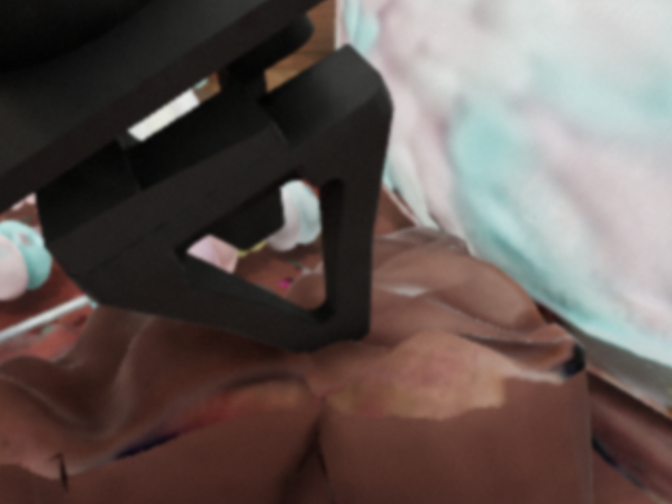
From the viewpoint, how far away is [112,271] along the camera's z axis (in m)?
0.173

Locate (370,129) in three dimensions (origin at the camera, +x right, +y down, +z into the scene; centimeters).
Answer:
(0.6, -2.3, 17.9)

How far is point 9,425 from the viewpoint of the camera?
0.234 meters

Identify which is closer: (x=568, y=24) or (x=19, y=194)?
(x=19, y=194)

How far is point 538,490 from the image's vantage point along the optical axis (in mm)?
238

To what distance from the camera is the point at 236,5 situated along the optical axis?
15.6 centimetres

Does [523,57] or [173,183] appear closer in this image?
[173,183]

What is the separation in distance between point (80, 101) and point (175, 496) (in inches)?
4.54

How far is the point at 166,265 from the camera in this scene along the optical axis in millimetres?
179

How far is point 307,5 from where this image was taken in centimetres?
15.6

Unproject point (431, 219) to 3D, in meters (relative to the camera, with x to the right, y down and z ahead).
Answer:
(0.034, -0.012, 0.344)

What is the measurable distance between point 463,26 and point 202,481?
0.588 feet

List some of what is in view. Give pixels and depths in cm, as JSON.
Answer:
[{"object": "brown cloth", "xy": [133, 473], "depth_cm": 22.8}]

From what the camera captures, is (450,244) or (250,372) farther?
(450,244)

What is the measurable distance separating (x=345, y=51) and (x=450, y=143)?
14.3 cm

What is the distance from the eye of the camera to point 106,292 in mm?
175

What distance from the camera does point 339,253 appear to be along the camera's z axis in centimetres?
20.9

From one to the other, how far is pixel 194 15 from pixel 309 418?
105 millimetres
